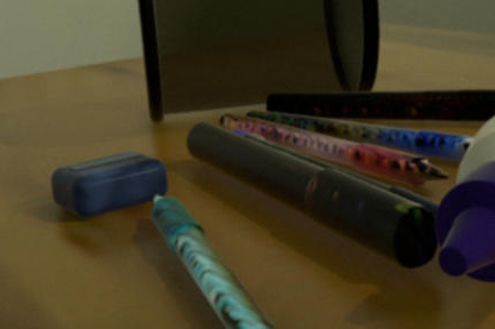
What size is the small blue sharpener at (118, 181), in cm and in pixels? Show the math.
Actual size ≈ 3.5 cm
Endpoints: (52, 197), (166, 170)
Size in the image = sqrt((166 - 52)^2 + (197 - 170)^2) = 117 px
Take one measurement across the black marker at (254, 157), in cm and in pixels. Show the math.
Actual size ≈ 1.3 cm
Endpoints: (244, 183), (260, 143)
Size in the image = sqrt((260 - 244)^2 + (183 - 143)^2) = 43 px
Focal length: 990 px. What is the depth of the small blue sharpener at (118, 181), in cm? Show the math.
Depth = focal length * actual size / size in the image = 990 * 3.5 / 117 = 29.6 cm
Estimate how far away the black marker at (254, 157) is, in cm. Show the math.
Depth = focal length * actual size / size in the image = 990 * 1.3 / 43 = 29.9 cm
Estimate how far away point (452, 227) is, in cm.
19.7
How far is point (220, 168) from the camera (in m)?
0.322
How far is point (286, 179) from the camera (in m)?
0.277
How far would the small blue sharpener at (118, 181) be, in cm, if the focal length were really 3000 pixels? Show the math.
Depth = focal length * actual size / size in the image = 3000 * 3.5 / 117 = 89.7 cm
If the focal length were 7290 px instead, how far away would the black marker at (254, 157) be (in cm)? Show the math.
Depth = focal length * actual size / size in the image = 7290 * 1.3 / 43 = 220.4 cm
